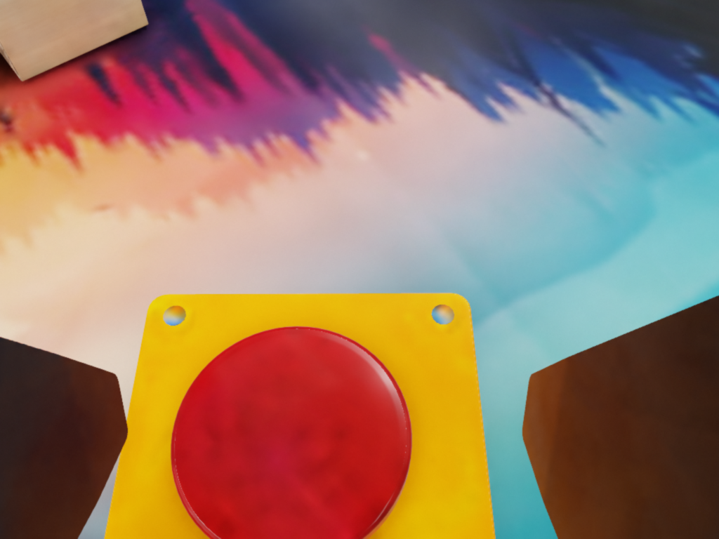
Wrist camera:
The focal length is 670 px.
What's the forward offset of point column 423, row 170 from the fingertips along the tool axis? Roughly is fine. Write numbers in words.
sixteen centimetres

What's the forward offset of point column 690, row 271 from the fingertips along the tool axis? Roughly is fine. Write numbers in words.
twelve centimetres

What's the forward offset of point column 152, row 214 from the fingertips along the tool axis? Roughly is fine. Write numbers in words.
fourteen centimetres

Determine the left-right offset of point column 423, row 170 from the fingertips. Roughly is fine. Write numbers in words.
three centimetres to the right

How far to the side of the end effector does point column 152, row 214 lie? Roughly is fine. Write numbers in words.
seven centimetres to the left

